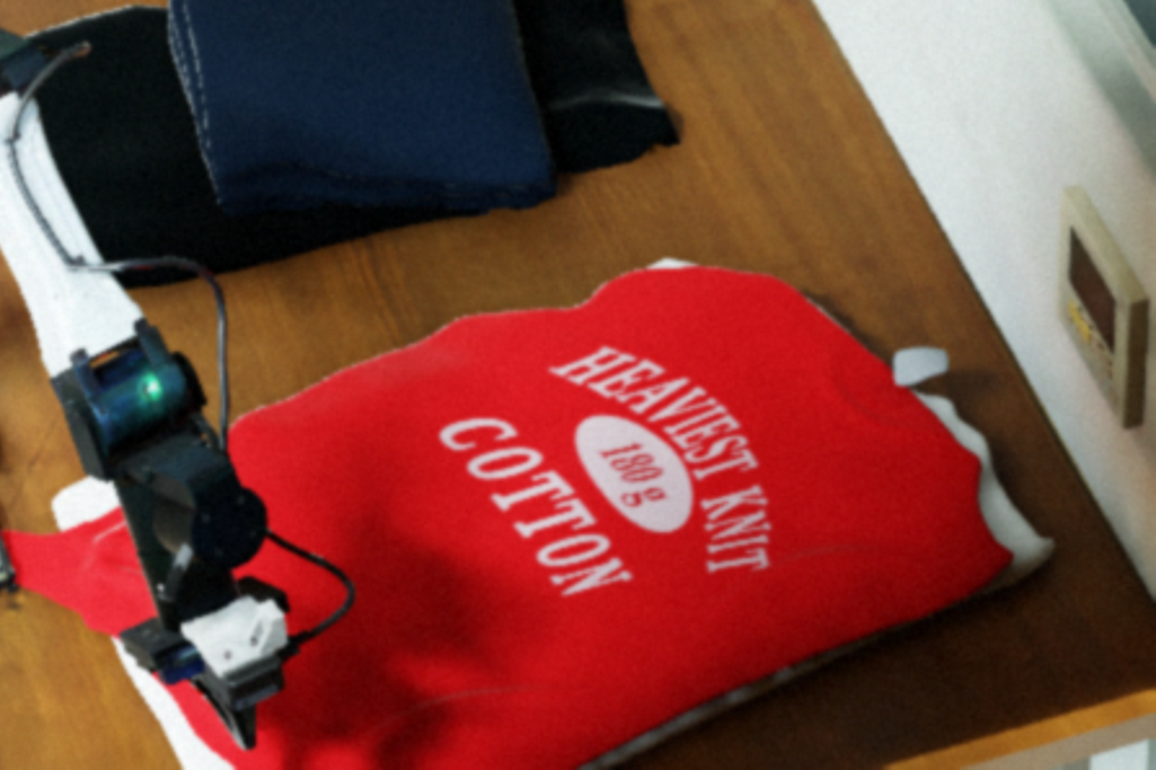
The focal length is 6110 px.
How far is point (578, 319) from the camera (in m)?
4.407
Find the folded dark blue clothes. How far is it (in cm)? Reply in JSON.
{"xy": [347, 99], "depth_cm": 455.2}
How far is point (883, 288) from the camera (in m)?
4.454
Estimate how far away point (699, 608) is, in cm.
418.5
